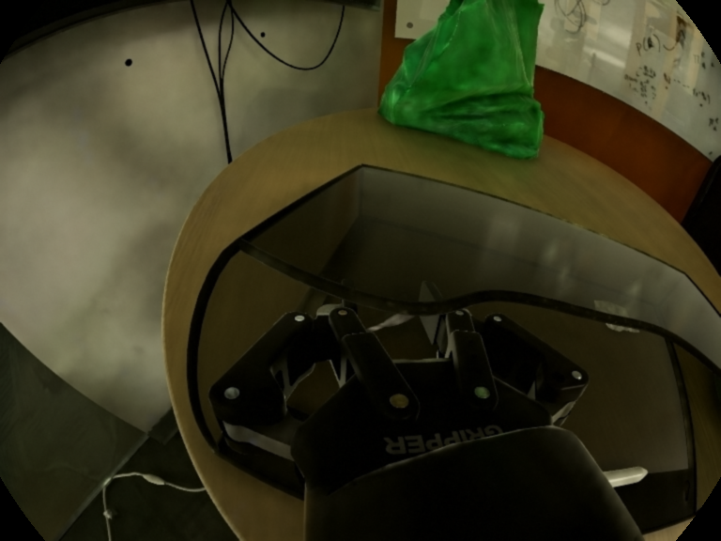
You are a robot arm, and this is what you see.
Tell me the distance from the camera to the white pen at (x=611, y=473). Report lengths in cm.
8.3
Tell me the distance from the viewpoint to the green bag at (x=453, y=88). Report lengths in cm.
30.9
Need to know the nearer one: pixel (x=256, y=149) or pixel (x=436, y=412).
pixel (x=436, y=412)
What is the depth value of pixel (x=391, y=156)? Report lengths in cm.
36.0
how far away is pixel (x=392, y=46) from the camera in this shot
Report lengths in cm.
80.9
Pixel (x=394, y=80) — depth? Report lengths in cm.
40.1
Say how far the white pen at (x=611, y=473) is from the green bag at (x=453, y=88). Report lengths in cm.
41.5
Is pixel (x=148, y=349) in excess of 30 cm from the lens? Reply YES or NO.
YES
